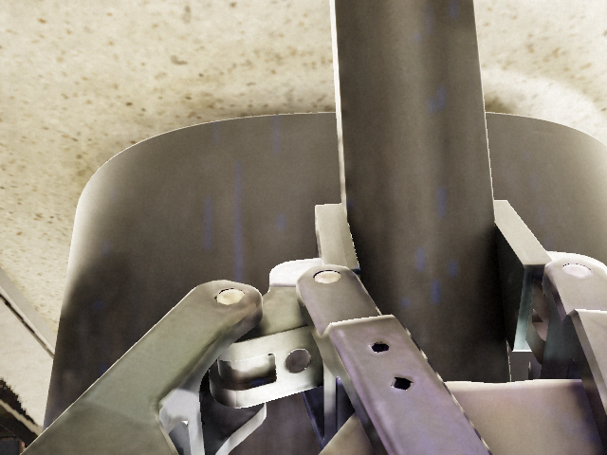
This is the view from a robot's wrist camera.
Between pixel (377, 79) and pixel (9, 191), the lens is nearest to pixel (377, 79).
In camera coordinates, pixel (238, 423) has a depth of 12.1 cm.
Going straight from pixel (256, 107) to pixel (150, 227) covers 7.3 cm.
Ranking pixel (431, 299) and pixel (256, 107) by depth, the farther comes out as pixel (256, 107).
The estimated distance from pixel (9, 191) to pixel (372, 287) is 22.6 cm.
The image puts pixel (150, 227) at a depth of 22.8 cm.
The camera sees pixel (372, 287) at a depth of 14.7 cm.
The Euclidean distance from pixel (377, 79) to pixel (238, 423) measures 8.8 cm.
